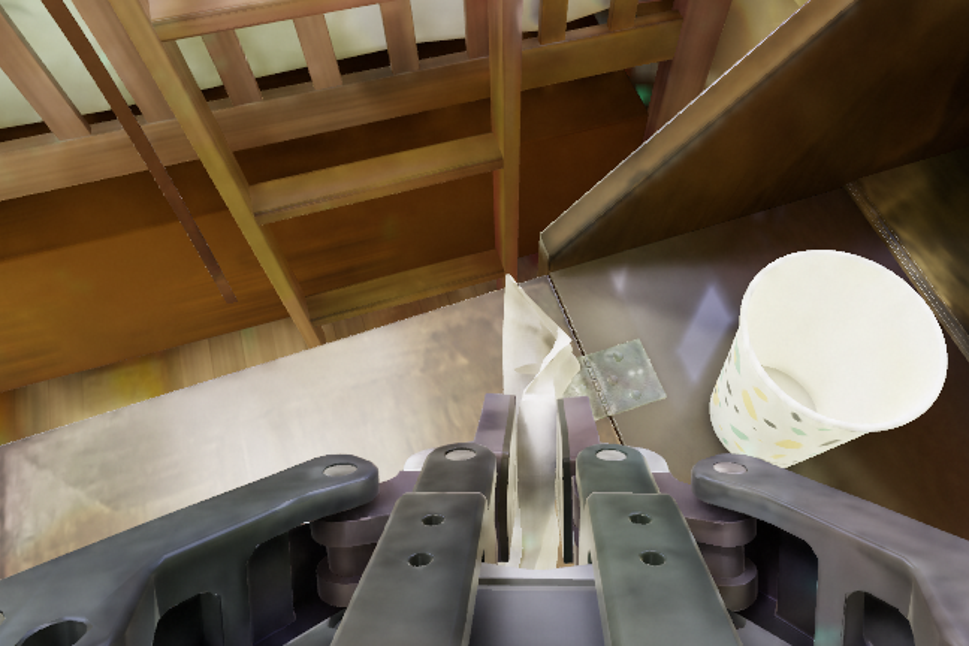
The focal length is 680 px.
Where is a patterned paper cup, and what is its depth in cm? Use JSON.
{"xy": [809, 374], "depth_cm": 38.7}
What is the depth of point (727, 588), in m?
0.104
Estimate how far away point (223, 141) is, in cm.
83.6
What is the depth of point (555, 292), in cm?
43.0
